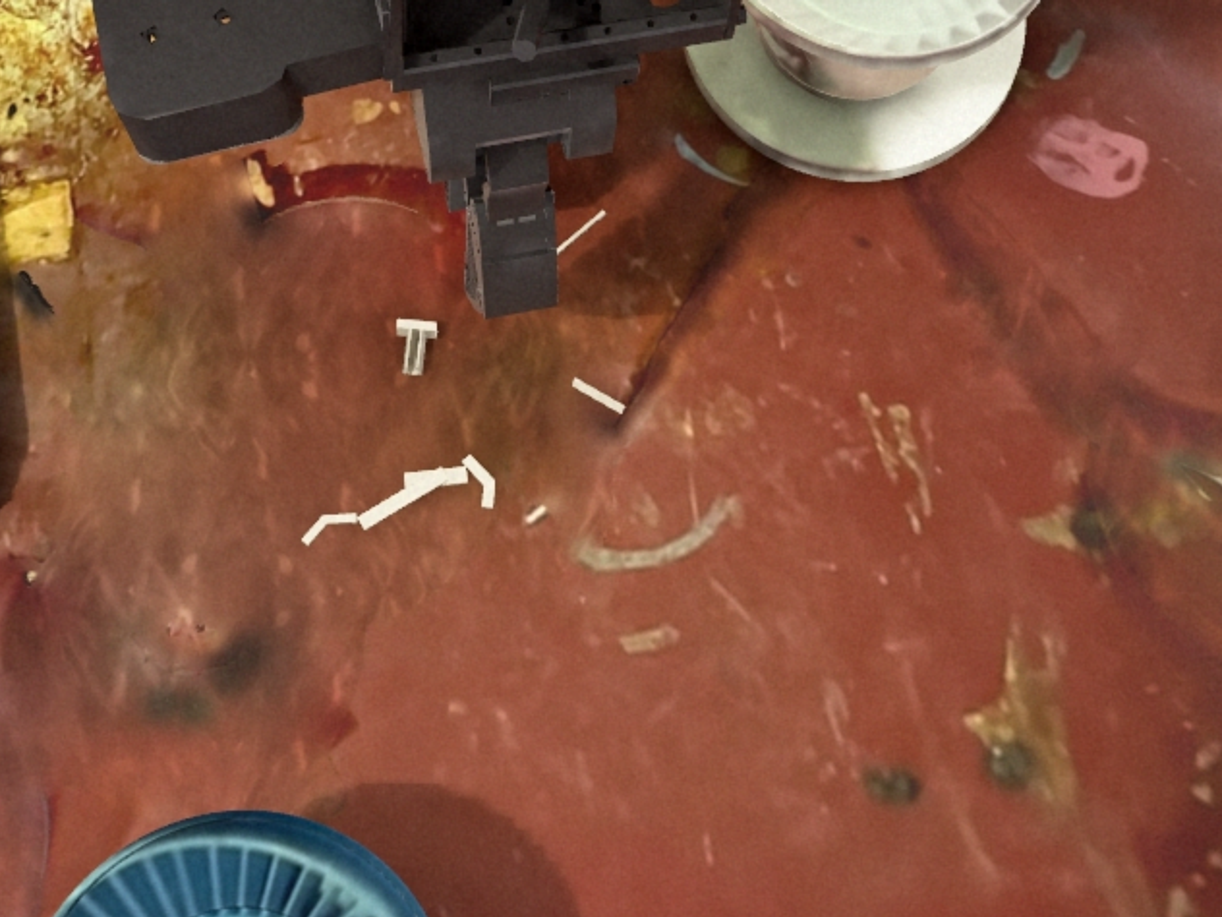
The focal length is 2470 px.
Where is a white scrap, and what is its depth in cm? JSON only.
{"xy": [397, 503], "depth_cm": 88.6}
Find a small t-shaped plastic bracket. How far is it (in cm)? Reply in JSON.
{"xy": [422, 327], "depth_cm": 90.2}
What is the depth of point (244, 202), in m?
0.924
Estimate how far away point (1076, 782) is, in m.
0.870
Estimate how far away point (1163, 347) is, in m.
0.925
